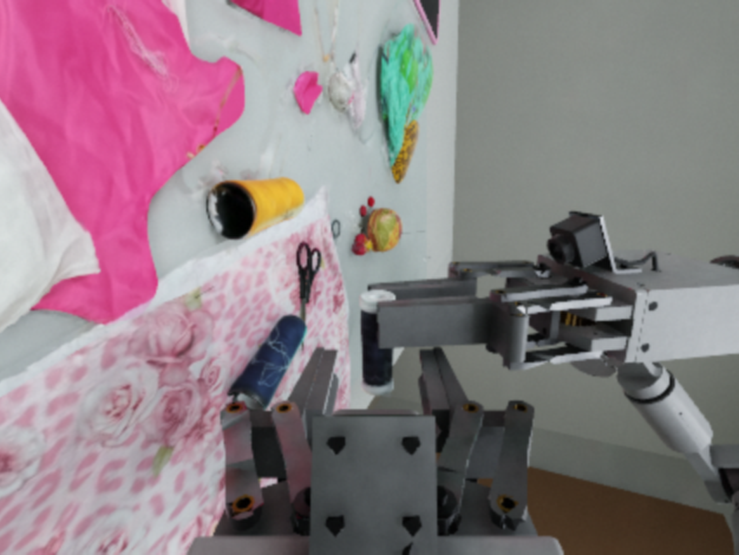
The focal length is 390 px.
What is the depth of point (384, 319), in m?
0.200
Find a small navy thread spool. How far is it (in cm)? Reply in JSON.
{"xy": [373, 368], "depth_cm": 22.2}
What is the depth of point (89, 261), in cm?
23.6
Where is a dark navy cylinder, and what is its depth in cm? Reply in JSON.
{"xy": [290, 335], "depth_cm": 41.1}
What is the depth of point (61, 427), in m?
0.240
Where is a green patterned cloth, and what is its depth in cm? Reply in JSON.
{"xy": [413, 89], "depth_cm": 67.7}
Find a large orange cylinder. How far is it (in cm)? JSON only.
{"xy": [233, 221], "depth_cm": 35.1}
